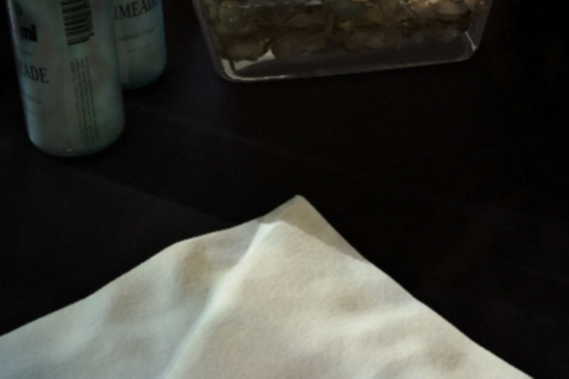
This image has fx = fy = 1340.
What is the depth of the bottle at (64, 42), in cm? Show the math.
True span ≈ 4.7 cm
Edge pixels: (12, 49), (115, 37)
Span in pixels = √((115 - 12)² + (49 - 37)²) = 104 px
Depth = focal length · true span / span in pixels = 1340 · 4.7 / 104 = 60.6 cm
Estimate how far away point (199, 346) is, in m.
0.51
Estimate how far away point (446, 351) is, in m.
0.52
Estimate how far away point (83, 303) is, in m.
0.54
